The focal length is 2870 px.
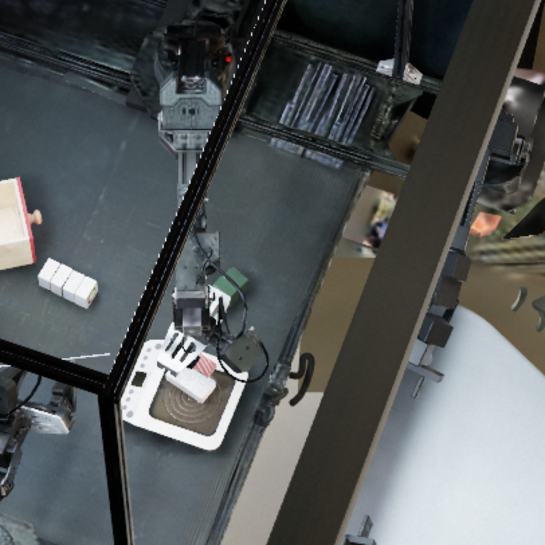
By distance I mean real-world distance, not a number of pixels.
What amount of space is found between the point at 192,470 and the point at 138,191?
1.651ft

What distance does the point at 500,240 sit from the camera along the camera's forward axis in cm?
489.5

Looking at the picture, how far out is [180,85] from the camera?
4.389 m

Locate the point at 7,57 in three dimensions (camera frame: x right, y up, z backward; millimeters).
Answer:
(-448, 364, -4842)

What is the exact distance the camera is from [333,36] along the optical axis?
4905 millimetres

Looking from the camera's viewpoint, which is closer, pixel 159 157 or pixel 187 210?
pixel 187 210

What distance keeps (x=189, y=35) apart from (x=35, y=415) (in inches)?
28.80

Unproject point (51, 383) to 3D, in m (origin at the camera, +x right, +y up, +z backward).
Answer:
(-0.352, -0.177, -4.581)

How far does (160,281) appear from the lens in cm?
323.2

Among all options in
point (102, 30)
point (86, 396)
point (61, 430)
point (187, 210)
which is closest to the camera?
point (187, 210)

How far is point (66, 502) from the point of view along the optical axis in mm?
4493

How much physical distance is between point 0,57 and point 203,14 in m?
0.384

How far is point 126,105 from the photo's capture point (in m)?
4.781

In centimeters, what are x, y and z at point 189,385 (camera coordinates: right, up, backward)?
(-13.0, -17.9, -452.1)

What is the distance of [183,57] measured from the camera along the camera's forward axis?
4506 millimetres

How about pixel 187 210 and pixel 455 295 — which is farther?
pixel 455 295

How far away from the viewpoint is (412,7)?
462.9cm

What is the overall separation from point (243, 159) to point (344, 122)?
0.182 metres

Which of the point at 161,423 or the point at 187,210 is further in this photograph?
the point at 161,423

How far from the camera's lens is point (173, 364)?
4.362 meters

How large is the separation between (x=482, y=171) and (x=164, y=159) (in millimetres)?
637

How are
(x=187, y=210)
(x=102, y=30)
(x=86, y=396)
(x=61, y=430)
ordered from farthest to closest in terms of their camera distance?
(x=102, y=30) → (x=86, y=396) → (x=61, y=430) → (x=187, y=210)

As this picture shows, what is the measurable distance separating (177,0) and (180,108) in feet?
1.664
